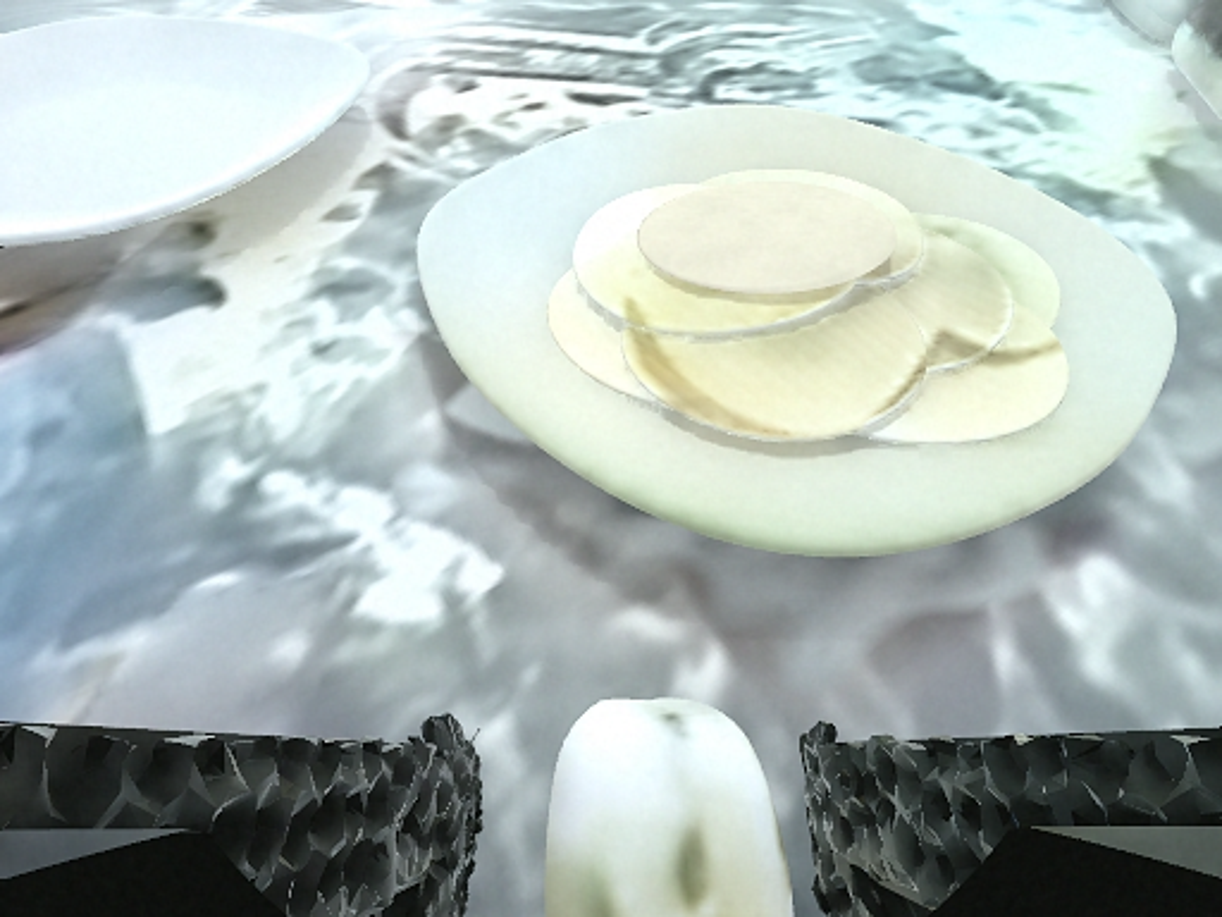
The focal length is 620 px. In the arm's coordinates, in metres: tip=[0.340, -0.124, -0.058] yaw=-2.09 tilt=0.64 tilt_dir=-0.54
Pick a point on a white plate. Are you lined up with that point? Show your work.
White plate: at (748, 485)
Going straight down, the gripper lands at: (633, 814)
Gap right in the image ≈ 0.024 m
Gap up in the image ≈ 0.056 m
Image right, in the arm's axes = (cos(yaw), sin(yaw)) = (cos(-2.09), sin(-2.09)) = (-0.496, -0.868)
Image up, in the arm's axes = (-sin(yaw), cos(yaw)) = (0.868, -0.496)
Move = gap right × image right + gap up × image up = 0.024 × (-0.496, -0.868) + 0.056 × (0.868, -0.496) = (0.037, -0.049) m
Goal = tip + move = (0.340, -0.124) + (0.037, -0.049) = (0.377, -0.173) m
Distance to move = √(0.037² + (-0.049)²) = 0.061 m
Lined up (within 0.02 m)? 0.061 ≥ 0.02, so no
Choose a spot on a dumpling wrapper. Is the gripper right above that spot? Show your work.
Dumpling wrapper: at (774, 242)
Going straight down, the gripper lands at: (633, 814)
Gap right in the image ≈ 0.041 m
Gap up in the image ≈ 0.138 m
Image right, in the arm's axes = (cos(yaw), sin(yaw)) = (cos(-2.09), sin(-2.09)) = (-0.496, -0.868)
Image up, in the arm's axes = (-sin(yaw), cos(yaw)) = (0.868, -0.496)
Move = gap right × image right + gap up × image up = 0.041 × (-0.496, -0.868) + 0.138 × (0.868, -0.496) = (0.099, -0.104) m
Goal = tip + move = (0.340, -0.124) + (0.099, -0.104) = (0.439, -0.228) m
Distance to move = √(0.099² + (-0.104)²) = 0.144 m
Lined up (within 0.02 m)? 0.144 ≥ 0.02, so no
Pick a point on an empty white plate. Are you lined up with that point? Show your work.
Empty white plate: at (96, 156)
Going straight down, the gripper lands at: (633, 814)
Gap right in the image ≈ -0.193 m
Gap up in the image ≈ 0.212 m
Image right, in the arm's axes = (cos(yaw), sin(yaw)) = (cos(-2.09), sin(-2.09)) = (-0.496, -0.868)
Image up, in the arm's axes = (-sin(yaw), cos(yaw)) = (0.868, -0.496)
Move = gap right × image right + gap up × image up = -0.193 × (-0.496, -0.868) + 0.212 × (0.868, -0.496) = (0.280, 0.062) m
Goal = tip + move = (0.340, -0.124) + (0.280, 0.062) = (0.620, -0.062) m
Distance to move = √(0.280² + 0.062²) = 0.287 m
Lined up (within 0.02 m)? 0.287 ≥ 0.02, so no
